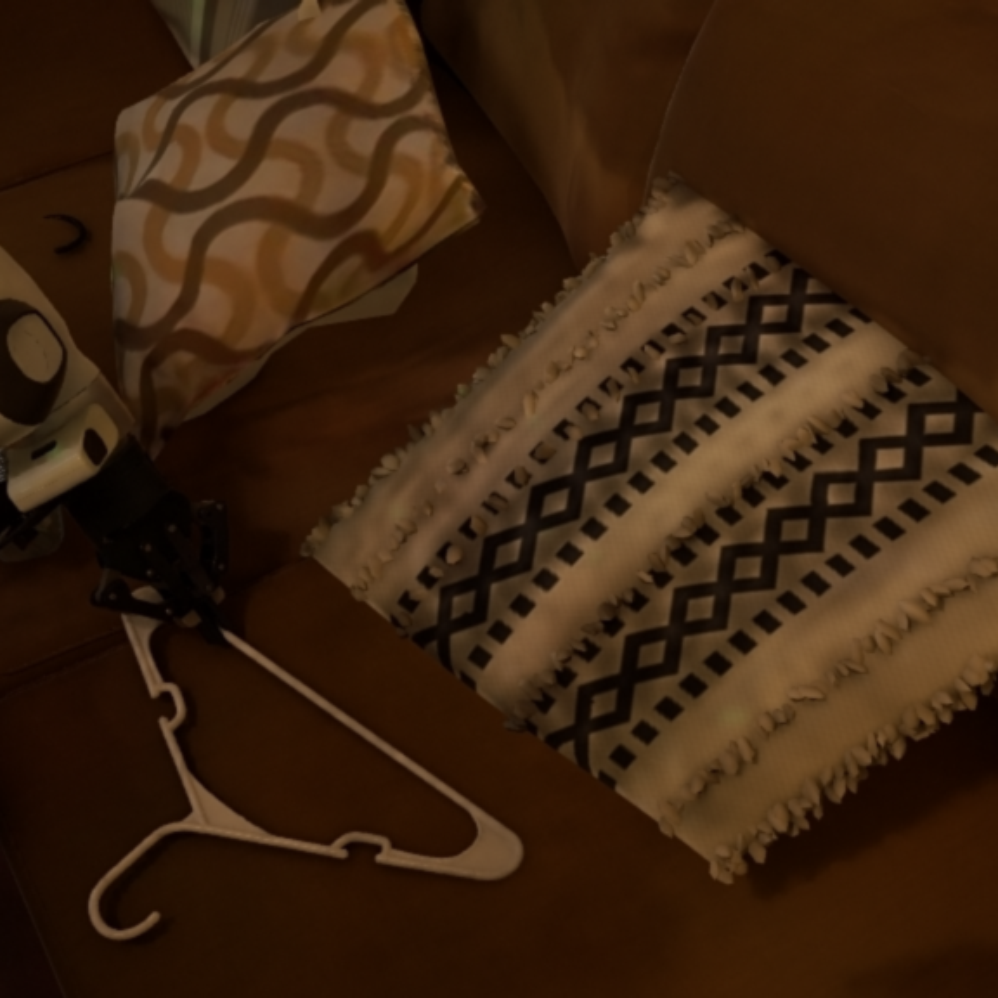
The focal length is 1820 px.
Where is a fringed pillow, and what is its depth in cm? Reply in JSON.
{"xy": [745, 569], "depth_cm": 127.7}
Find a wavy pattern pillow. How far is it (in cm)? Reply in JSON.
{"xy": [293, 181], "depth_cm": 152.6}
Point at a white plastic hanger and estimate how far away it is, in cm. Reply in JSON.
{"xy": [496, 860], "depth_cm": 133.8}
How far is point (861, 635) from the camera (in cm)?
125.5
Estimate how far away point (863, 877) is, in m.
1.35
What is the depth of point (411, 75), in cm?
152.6
